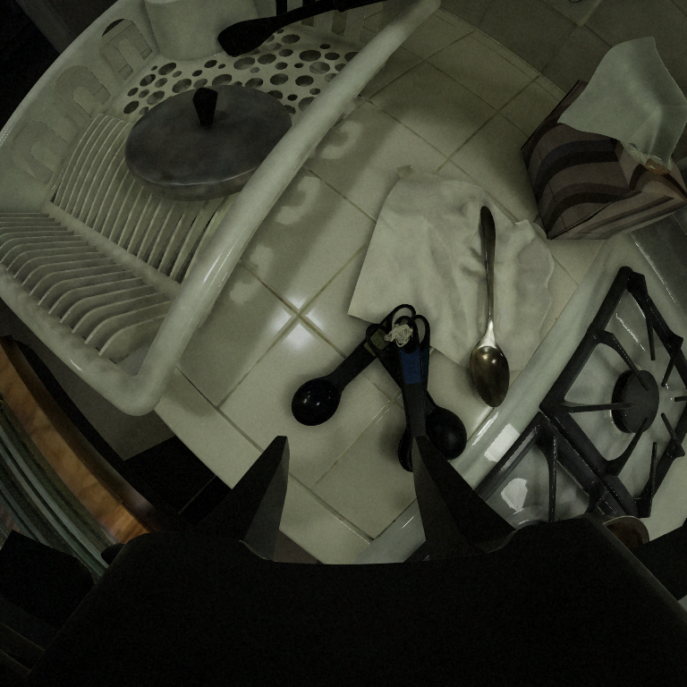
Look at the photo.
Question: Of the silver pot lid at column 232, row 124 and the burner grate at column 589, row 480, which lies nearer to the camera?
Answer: The silver pot lid, it seems.

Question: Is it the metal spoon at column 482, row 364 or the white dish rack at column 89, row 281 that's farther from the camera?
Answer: The metal spoon is more distant.

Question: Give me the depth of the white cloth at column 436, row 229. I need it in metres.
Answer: 0.302 m from the camera.

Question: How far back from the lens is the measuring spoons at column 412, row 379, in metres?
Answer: 0.276 m, roughly.

